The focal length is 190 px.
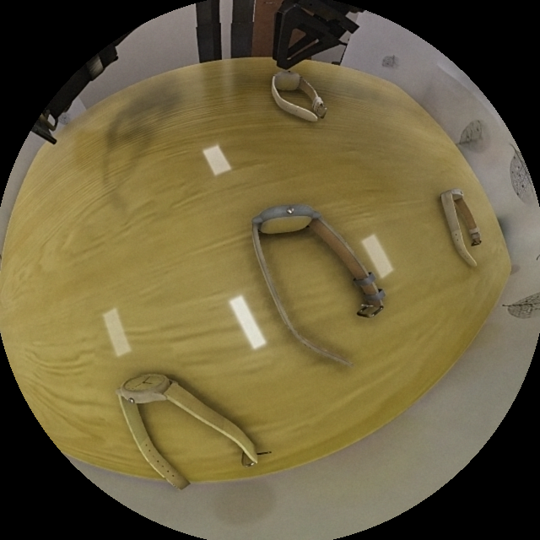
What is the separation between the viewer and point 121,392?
67 mm

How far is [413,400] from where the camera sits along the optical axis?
106 millimetres

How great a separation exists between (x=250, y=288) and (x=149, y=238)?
0.266 feet

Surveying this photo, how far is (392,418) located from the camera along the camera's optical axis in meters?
0.101

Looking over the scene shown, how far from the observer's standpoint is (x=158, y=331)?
4.08 inches

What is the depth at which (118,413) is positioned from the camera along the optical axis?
83 mm

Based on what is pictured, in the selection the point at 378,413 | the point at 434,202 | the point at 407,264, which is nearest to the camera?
the point at 378,413

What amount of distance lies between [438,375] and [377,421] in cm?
8.0

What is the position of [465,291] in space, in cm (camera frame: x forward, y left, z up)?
(13.6, -22.4, -2.5)

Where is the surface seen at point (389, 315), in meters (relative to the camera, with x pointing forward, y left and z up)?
(0.121, -0.089, -0.034)

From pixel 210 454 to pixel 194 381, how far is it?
0.063m

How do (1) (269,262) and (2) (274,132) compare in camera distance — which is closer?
(1) (269,262)

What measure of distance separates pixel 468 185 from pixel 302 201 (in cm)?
37.6

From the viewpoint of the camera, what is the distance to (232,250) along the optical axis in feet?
0.394

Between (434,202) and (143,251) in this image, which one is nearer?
(143,251)

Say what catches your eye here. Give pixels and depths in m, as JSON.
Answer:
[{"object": "white watch", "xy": [287, 82], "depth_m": 0.162}, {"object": "beige watch", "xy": [170, 390], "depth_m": 0.080}, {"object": "grey watch", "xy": [304, 217], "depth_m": 0.097}]

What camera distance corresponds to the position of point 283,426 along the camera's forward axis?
0.097m

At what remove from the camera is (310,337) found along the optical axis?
11.2 centimetres
